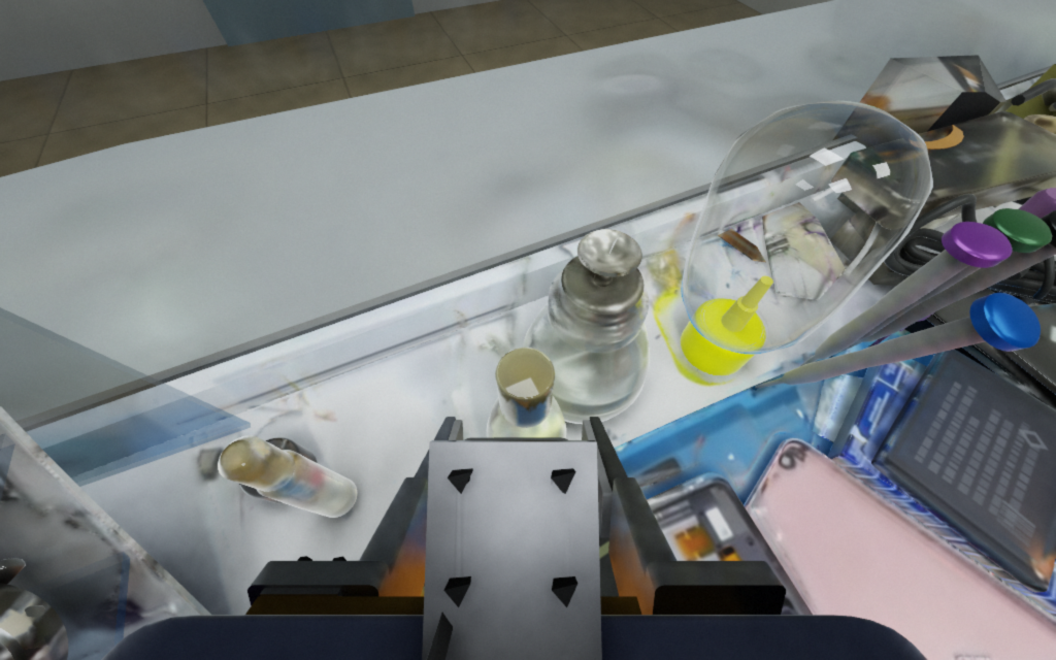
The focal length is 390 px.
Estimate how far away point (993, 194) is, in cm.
25.5
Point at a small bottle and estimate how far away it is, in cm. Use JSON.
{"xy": [326, 490], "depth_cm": 17.1}
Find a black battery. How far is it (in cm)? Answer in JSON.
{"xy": [983, 450], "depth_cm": 19.1}
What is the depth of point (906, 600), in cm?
17.5
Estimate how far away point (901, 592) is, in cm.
17.7
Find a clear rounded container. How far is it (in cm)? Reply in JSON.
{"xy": [866, 184], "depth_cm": 12.8}
